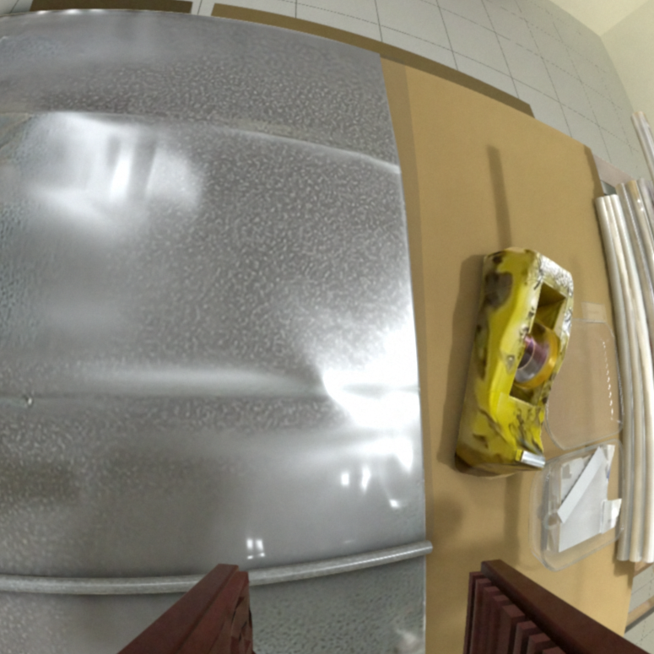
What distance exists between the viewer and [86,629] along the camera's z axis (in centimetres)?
18.7

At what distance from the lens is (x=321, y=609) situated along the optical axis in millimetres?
239

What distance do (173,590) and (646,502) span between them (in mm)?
444

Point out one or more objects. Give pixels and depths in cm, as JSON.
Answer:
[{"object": "yellow tape dispenser", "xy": [511, 334], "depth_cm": 28.5}, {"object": "thin grey rod", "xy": [13, 586], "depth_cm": 17.0}]

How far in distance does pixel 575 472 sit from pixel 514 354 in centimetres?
14.8

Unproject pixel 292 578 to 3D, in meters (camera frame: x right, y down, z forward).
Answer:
(-0.022, 0.152, 0.229)

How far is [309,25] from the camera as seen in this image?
44.52 inches

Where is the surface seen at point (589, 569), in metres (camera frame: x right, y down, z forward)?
(0.268, 0.241, 0.331)

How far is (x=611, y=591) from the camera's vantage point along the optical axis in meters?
0.339

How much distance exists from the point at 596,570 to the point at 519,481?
17.2 centimetres

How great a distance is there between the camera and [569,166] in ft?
1.433

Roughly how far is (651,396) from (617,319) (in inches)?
3.68

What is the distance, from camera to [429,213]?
0.337 m

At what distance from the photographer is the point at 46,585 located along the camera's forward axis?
0.584ft

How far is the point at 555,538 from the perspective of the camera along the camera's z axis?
1.001ft

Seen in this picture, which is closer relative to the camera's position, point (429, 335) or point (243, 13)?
point (429, 335)

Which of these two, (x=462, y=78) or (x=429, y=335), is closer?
(x=429, y=335)

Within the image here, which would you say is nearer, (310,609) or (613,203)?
(310,609)
